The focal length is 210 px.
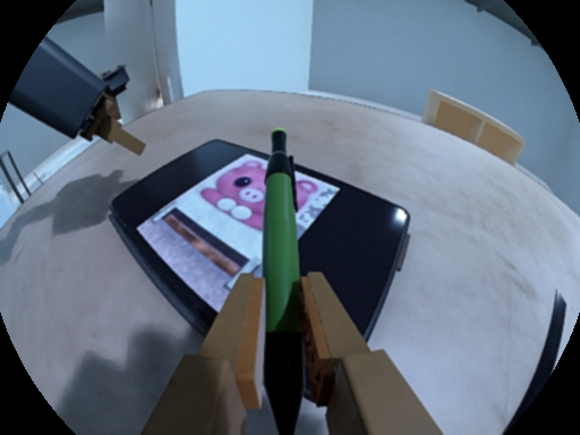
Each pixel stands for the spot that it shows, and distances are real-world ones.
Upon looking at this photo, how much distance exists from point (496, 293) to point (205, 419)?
232mm

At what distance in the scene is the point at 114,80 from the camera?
0.373 feet

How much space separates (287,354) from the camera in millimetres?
47

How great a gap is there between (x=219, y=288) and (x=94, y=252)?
0.151m

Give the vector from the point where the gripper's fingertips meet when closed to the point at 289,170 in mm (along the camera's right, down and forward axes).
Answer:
(2, -44, 33)

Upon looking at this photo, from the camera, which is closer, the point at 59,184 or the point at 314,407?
the point at 314,407

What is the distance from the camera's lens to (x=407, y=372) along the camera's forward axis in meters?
0.089

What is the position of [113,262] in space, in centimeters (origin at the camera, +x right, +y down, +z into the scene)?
(-15.4, 3.9, 13.5)

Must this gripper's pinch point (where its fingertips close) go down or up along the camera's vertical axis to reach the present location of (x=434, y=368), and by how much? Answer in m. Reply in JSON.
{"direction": "down", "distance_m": 0.074}

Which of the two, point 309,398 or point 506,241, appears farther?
point 506,241

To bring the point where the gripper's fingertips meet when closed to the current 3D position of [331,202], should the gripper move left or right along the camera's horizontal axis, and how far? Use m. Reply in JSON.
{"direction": "right", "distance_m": 0.037}

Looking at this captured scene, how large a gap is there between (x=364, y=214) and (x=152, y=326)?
0.582 feet

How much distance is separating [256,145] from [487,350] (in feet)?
1.134

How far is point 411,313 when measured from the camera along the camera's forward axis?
118 millimetres

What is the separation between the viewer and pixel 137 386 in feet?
0.240

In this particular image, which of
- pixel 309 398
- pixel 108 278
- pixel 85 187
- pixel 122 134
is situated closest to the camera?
pixel 309 398

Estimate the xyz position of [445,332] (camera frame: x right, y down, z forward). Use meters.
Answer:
(0.110, 0.081, 0.104)

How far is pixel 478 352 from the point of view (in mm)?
86

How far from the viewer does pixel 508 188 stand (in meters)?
0.261

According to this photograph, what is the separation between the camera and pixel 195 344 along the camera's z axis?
0.101 metres

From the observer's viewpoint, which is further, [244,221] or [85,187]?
[85,187]

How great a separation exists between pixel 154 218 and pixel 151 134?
308 millimetres

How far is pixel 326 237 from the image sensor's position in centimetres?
14.4

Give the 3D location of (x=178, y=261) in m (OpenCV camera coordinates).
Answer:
(-0.074, 0.029, 0.124)

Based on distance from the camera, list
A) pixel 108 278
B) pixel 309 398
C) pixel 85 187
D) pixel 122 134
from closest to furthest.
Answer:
pixel 309 398 < pixel 108 278 < pixel 122 134 < pixel 85 187

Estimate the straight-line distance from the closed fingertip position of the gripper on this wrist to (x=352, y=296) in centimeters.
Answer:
6.9

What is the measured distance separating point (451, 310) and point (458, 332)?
0.061 feet
